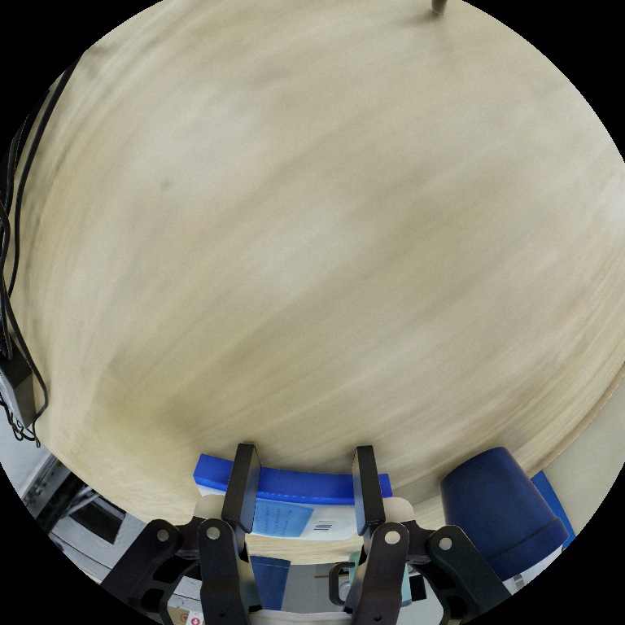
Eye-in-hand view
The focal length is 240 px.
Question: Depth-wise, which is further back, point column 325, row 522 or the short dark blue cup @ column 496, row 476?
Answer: point column 325, row 522

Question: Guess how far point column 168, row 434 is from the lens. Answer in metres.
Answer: 0.095 m

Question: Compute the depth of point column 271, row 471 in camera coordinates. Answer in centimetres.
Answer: 9.9 cm

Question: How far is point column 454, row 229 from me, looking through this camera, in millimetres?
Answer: 56 mm

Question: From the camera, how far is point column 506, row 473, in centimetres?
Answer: 8.1 cm

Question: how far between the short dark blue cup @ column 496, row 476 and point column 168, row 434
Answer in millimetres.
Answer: 180 mm

